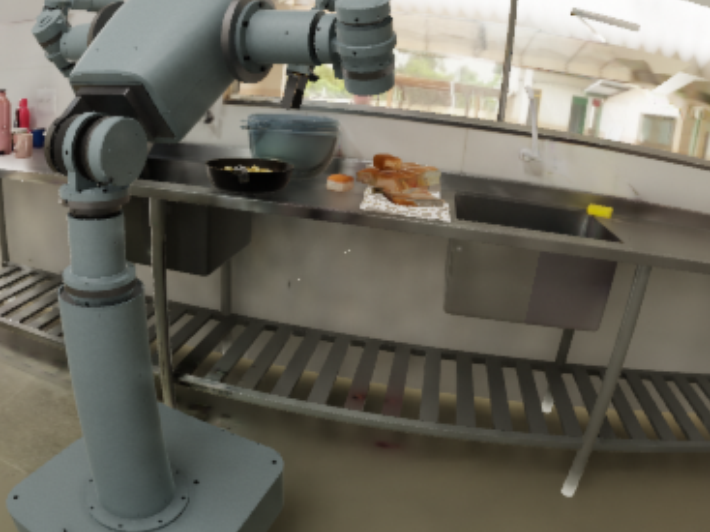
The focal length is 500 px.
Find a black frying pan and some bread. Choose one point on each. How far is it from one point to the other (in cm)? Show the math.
Black frying pan: at (275, 182), depth ~ 139.2 cm
Bread: at (401, 198), depth ~ 145.0 cm
Offset across the image ~ 36.2 cm
Depth offset = 145.0 - 139.2 = 5.8 cm
Distance = sqrt(offset across the image**2 + depth offset**2) = sqrt(36.2**2 + 5.8**2) = 36.7 cm
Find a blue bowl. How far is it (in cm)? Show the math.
Location: (316, 142)
Edges: (249, 149), (332, 155)
Apparent span = sqrt((332 - 249)**2 + (155 - 149)**2) = 83 px
True span ~ 27.9 cm
Depth = focal length * true span / apparent span = 500 * 27.9 / 83 = 168.1 cm
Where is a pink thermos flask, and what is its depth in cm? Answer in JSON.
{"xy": [2, 115], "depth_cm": 164.1}
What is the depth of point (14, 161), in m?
1.593
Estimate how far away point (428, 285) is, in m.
1.966
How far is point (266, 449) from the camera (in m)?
1.145
